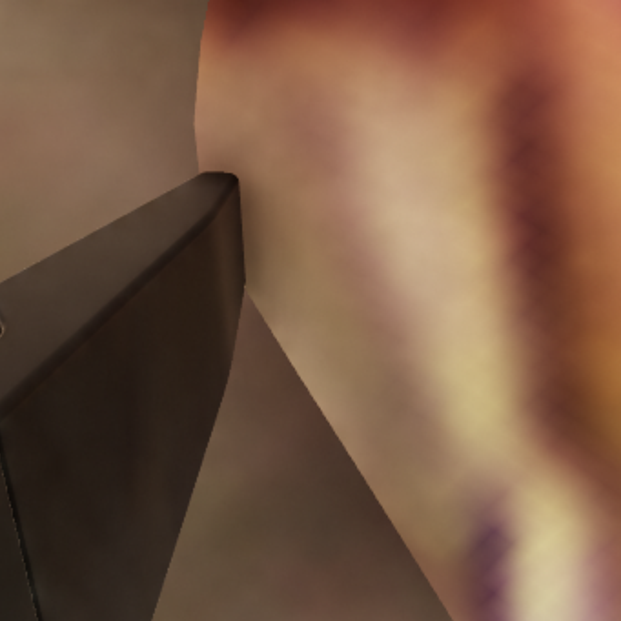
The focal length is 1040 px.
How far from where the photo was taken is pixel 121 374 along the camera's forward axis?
0.08 metres

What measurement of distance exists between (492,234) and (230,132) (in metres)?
0.03

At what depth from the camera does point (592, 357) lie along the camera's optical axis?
0.10 m

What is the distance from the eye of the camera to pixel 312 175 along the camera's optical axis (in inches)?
3.96

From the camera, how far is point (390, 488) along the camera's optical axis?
112 mm

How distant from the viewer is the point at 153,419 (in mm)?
85

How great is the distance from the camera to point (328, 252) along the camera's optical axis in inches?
4.06

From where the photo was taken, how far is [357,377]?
4.25 inches

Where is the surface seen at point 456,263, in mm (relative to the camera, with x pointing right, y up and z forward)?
(14, 4, 98)

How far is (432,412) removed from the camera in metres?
0.11

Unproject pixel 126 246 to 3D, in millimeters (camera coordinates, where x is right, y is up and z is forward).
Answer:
(-15, 5, 86)

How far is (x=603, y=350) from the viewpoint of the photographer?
9.5cm

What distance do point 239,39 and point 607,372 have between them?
0.155 feet

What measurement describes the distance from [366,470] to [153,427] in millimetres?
33

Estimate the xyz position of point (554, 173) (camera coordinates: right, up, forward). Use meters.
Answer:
(0.022, 0.012, 0.090)
